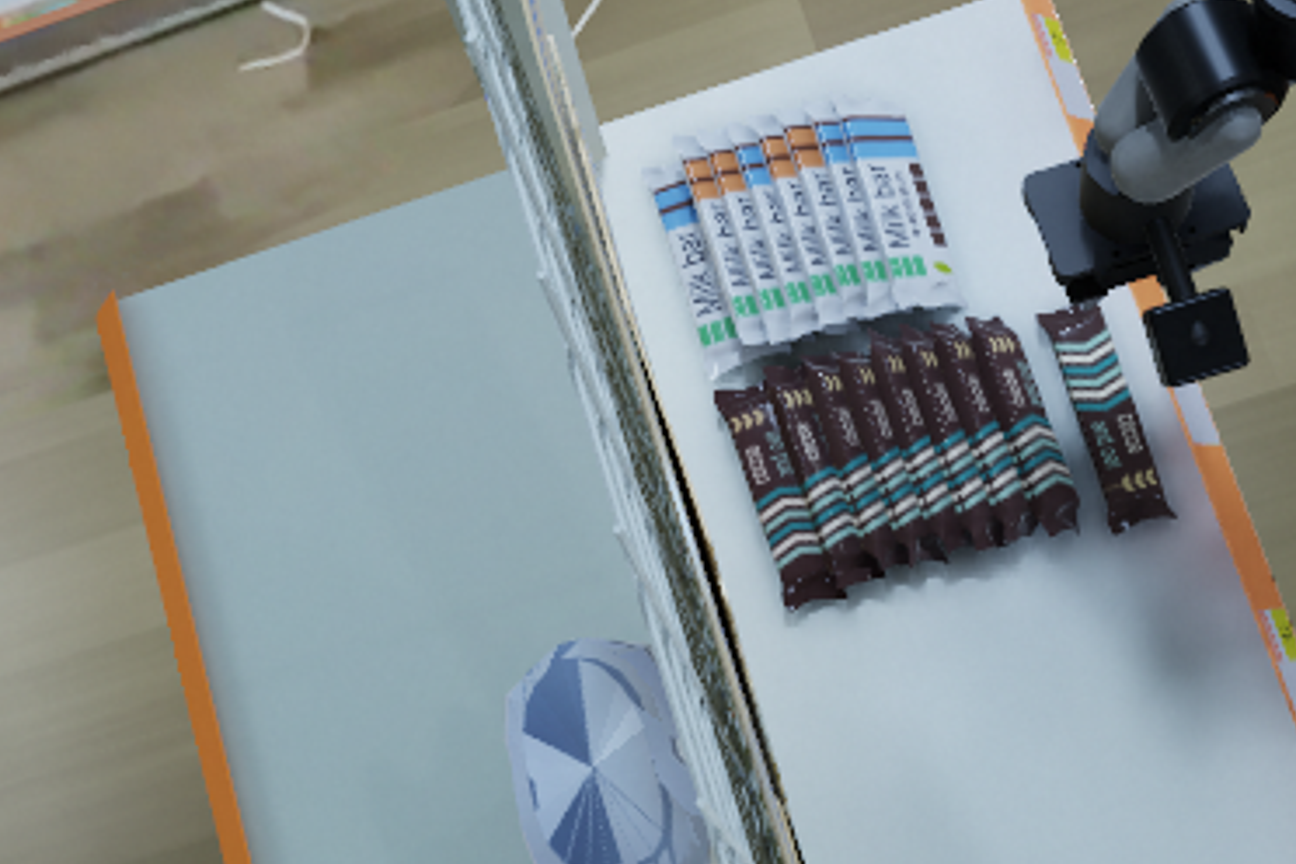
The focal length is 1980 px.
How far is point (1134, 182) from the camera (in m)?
0.977
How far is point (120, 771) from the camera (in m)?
2.238
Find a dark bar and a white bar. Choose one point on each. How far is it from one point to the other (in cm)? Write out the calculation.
Dark bar: pixel (893, 479), depth ≈ 119.6 cm
White bar: pixel (844, 273), depth ≈ 122.8 cm
Gap across the image ≈ 13.1 cm
Depth gap = 122.8 - 119.6 = 3.2 cm
Straight-line distance = √(gap across the image² + depth gap²) = √(13.1² + 3.2²) = 13.5 cm
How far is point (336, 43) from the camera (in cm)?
239.1
